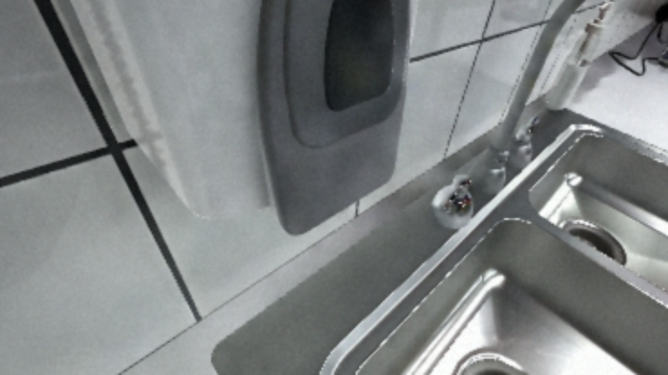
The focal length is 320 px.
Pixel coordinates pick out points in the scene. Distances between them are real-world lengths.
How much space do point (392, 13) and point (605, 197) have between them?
795 mm

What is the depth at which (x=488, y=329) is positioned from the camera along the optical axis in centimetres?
44.8

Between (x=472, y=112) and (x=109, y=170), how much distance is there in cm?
47.3

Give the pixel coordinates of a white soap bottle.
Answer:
(573, 67)

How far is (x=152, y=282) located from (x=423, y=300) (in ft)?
0.828

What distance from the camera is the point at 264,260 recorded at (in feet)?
1.135

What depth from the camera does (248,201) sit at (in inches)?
5.73

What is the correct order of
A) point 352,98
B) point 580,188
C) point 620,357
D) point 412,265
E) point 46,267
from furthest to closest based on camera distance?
point 580,188 → point 620,357 → point 412,265 → point 46,267 → point 352,98

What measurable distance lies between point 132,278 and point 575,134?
77.0 cm

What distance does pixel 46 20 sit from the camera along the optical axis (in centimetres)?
14.8

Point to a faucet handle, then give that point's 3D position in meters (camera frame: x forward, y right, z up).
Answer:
(457, 186), at (0.384, 0.157, 0.002)

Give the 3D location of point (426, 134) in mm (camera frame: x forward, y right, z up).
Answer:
(433, 133, 75)

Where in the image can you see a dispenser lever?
(311,146)

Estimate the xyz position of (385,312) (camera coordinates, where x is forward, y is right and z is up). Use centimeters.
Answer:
(33.8, 5.7, -13.0)

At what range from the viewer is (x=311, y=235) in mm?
379

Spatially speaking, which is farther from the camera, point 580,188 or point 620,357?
point 580,188

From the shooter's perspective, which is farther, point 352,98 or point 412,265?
point 412,265

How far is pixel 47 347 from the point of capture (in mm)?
240

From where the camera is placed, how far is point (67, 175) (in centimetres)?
18.7

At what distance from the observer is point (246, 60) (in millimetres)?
106
